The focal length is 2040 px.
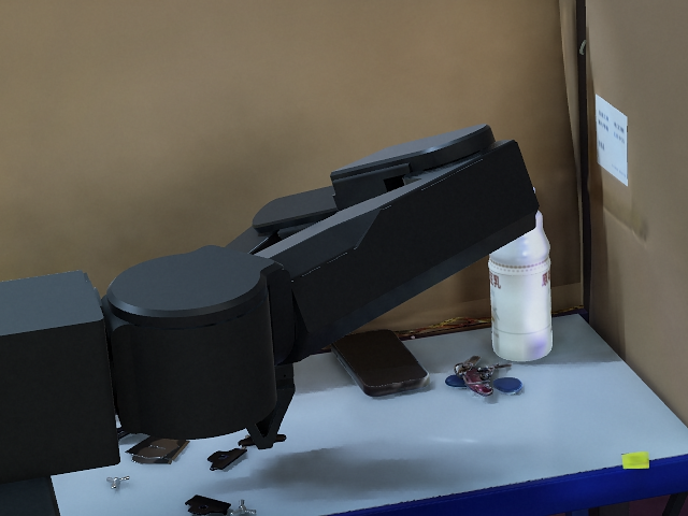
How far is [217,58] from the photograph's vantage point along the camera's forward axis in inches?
87.51

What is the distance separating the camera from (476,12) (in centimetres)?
227.6

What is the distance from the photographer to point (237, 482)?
6.754 feet

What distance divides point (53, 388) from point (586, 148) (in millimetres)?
1009

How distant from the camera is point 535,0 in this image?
2288mm

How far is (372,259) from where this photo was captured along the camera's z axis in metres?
1.642

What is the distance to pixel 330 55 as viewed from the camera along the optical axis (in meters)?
2.252

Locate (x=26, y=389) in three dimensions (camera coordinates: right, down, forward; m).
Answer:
(-0.229, 0.095, 1.466)

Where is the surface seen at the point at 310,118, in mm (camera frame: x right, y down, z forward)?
(-38, -155, 2268)

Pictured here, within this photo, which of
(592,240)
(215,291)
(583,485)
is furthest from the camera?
(592,240)

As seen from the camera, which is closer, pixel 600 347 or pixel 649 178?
pixel 649 178

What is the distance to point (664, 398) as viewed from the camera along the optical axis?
2.165 m

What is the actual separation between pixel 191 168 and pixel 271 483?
0.396 m

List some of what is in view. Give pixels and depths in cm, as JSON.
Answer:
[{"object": "labelled cardboard panel", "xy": [634, 205], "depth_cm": 218.2}, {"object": "white milk bottle", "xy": [517, 275], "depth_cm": 224.0}, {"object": "metal blade", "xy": [163, 444], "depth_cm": 213.9}, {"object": "black phone", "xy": [376, 350], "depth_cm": 230.8}, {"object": "keys", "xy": [479, 386], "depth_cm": 220.9}]

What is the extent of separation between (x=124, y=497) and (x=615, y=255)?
61.8cm

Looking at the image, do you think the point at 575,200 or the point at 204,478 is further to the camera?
the point at 575,200

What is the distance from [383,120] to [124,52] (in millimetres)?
304

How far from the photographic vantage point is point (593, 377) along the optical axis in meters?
2.235
